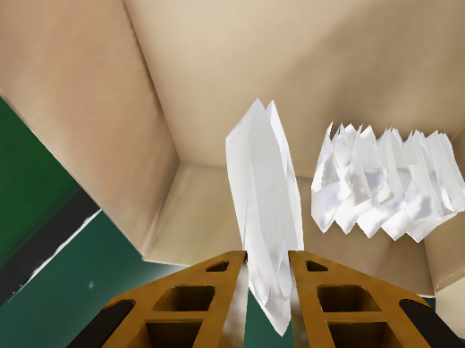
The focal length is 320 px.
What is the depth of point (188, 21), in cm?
21.4
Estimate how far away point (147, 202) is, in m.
0.277
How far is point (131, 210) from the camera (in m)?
0.250
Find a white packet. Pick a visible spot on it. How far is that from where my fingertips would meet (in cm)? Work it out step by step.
Where the fingertips would meet: at (266, 263), depth ≈ 9.4 cm
White packet: at (264, 149), depth ≈ 11.5 cm
Forward = object depth - fingertip depth = 11.5 - 9.4 = 2.1 cm
Right of the fingertips ≈ -0.1 cm
Down from the fingertips ≈ -3.3 cm
Distance = √(forward² + right² + down²) = √(2.1² + (-0.1)² + (-3.3)²) = 3.9 cm
